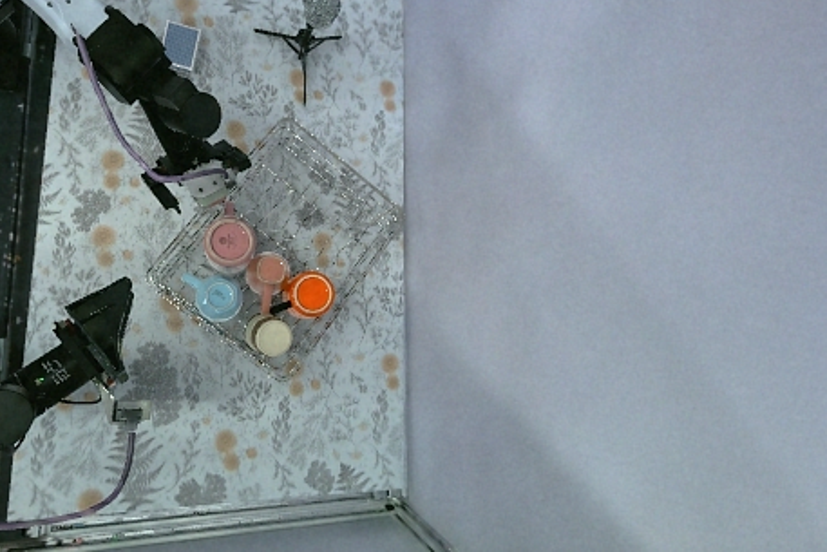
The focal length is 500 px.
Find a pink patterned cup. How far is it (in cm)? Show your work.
Position in the image: (227, 254)
Endpoints: (213, 267), (244, 221)
Size in the image = √((244 - 213)² + (267 - 221)²) = 55 px
Real size ≈ 9.2 cm
Distance = focal length × real size / size in the image = 500 × 9.2 / 55 = 83.6 cm
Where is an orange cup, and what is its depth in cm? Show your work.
Position in the image: (315, 297)
Endpoints: (282, 295), (334, 295)
Size in the image = 334 - 282 = 52 px
Real size ≈ 9.8 cm
Distance = focal length × real size / size in the image = 500 × 9.8 / 52 = 94.2 cm
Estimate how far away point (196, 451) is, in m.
0.918
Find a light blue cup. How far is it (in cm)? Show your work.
Position in the image: (227, 297)
Endpoints: (210, 320), (212, 275)
Size in the image = √((212 - 210)² + (320 - 275)²) = 45 px
Real size ≈ 7.6 cm
Distance = focal length × real size / size in the image = 500 × 7.6 / 45 = 84.4 cm
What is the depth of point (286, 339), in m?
0.883
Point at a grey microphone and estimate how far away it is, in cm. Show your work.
Position in the image: (319, 4)
Endpoints: (302, 0), (340, 0)
Size in the image = 340 - 302 = 38 px
Real size ≈ 4.9 cm
Distance = focal length × real size / size in the image = 500 × 4.9 / 38 = 64.5 cm
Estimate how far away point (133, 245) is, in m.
0.933
